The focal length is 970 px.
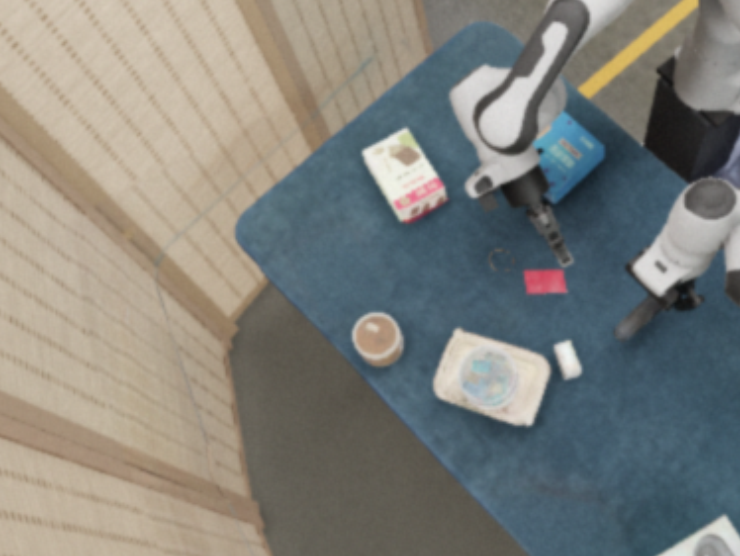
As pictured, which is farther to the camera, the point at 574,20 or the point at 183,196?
the point at 183,196

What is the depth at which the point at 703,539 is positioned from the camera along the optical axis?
1473mm

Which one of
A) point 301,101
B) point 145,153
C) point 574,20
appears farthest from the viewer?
point 301,101

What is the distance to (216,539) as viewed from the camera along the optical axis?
78.96 inches

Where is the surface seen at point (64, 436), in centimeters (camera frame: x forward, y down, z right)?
(148.1, 23.4, -45.0)

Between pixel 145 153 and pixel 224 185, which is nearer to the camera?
pixel 145 153

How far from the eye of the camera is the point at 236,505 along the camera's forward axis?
2281 millimetres

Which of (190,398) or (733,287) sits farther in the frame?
(190,398)

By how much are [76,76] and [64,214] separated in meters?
0.24

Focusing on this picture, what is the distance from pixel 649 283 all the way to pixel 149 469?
3.127 ft

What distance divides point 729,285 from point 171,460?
1.13 meters

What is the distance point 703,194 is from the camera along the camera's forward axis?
1330 millimetres

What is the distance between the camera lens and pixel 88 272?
5.817 ft

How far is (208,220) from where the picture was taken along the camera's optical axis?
2228 mm

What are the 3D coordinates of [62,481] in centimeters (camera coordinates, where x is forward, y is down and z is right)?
(141.2, 28.8, -43.1)

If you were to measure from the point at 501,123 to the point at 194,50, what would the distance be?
0.72 metres

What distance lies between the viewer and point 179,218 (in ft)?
6.99

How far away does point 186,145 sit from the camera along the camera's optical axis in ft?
6.56

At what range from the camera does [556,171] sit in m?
1.78

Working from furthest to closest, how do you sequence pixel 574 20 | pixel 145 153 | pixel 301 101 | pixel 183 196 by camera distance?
pixel 301 101
pixel 183 196
pixel 145 153
pixel 574 20

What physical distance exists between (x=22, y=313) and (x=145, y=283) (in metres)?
0.60

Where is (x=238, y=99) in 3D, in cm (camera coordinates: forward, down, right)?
(204.5, -37.0, -27.0)

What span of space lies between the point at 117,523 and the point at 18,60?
0.73m
